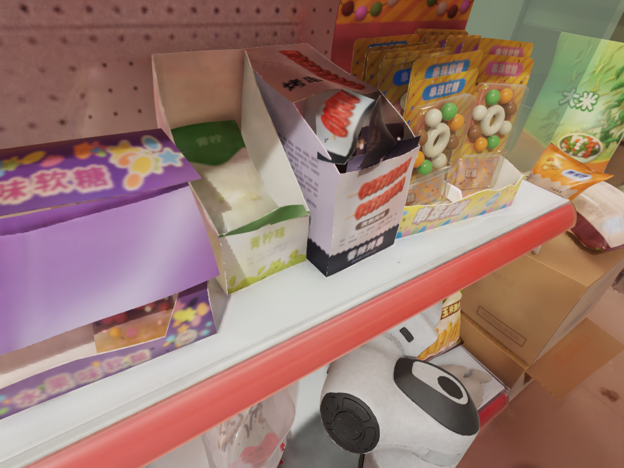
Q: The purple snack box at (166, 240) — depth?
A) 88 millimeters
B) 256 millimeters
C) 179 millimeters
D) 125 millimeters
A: B) 256 millimeters
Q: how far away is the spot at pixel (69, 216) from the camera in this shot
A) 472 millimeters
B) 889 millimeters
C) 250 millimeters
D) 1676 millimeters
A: C) 250 millimeters
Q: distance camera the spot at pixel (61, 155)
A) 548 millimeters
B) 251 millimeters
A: B) 251 millimeters
